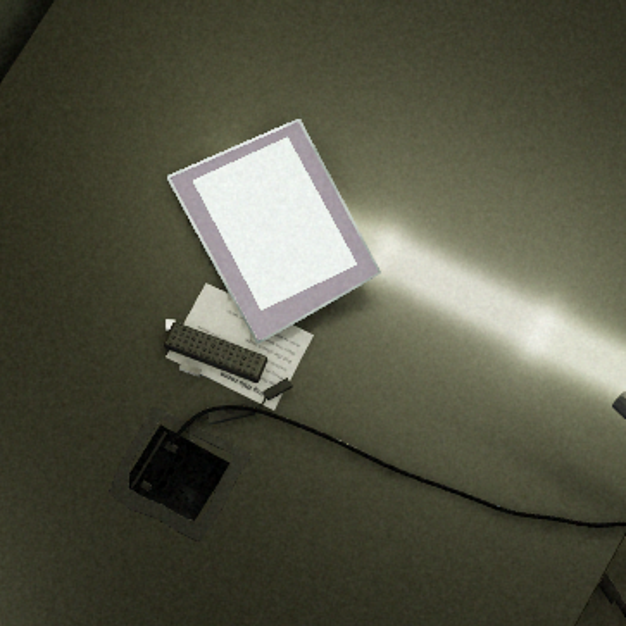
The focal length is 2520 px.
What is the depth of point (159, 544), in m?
3.763
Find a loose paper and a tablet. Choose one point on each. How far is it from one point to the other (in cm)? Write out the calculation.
Loose paper: at (223, 318), depth: about 387.7 cm
Tablet: at (245, 207), depth: about 390.8 cm
Offset in the image plane: about 17.6 cm
Depth offset = 390.8 - 387.7 = 3.1 cm
Distance = sqrt(offset in the image plane^2 + depth offset^2) = sqrt(17.6^2 + 3.1^2) = 17.9 cm
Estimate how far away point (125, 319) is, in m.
3.889
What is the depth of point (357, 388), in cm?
382.7
